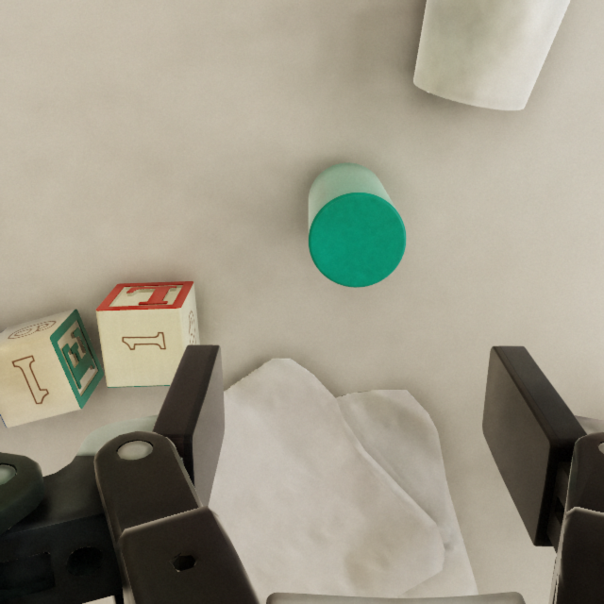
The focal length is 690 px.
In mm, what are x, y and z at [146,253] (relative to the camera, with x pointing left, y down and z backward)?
(59, -19, -261)

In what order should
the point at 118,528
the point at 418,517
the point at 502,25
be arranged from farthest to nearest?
the point at 418,517 → the point at 502,25 → the point at 118,528

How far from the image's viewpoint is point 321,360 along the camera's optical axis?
276 mm

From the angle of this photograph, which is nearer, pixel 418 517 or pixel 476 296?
pixel 476 296

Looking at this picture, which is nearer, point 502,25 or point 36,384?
point 502,25

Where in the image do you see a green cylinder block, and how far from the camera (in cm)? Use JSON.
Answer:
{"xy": [369, 250], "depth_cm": 19.8}

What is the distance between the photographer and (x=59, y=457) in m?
0.29

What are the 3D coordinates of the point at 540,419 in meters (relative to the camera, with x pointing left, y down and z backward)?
(-0.040, 0.020, -0.115)

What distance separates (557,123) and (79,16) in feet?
0.56

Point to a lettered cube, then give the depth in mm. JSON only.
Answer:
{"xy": [32, 363], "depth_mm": 244}

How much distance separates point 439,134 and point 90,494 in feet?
0.62

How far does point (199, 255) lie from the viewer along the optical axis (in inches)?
10.29

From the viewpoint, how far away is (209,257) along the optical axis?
0.26m

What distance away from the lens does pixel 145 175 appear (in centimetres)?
25.1

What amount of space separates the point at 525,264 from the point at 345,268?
0.10 m

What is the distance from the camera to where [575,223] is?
0.26 metres

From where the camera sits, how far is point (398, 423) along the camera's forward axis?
0.924 ft

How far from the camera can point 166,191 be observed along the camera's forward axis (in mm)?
253

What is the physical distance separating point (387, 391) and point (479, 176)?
0.09 metres
